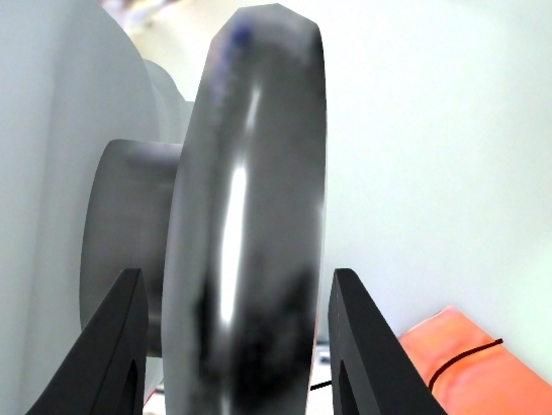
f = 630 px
Is the distance from the camera to pixel column 77, row 56 smaller than the distance from the camera to pixel column 125, row 148?

Yes.

Figure out whether pixel column 31, row 212 or pixel column 110, row 220 is nearer the camera.

Pixel column 31, row 212.

I want to know how far pixel column 199, row 159 is from the camera. A rough figure will do.

12 cm.

Give me the direct distance from pixel column 125, row 148 to pixel column 191, row 205. A rough figure will do.

5 cm.

Along the viewing direction, how far away is pixel column 191, row 205? A rough figure will do.

12 cm.

For this image, determine the depth of pixel column 260, row 339. A rough figure will do.

11 cm.

Give me the direct distance from pixel column 77, row 56 to pixel column 260, row 339. A rough figure will do.

7 cm.

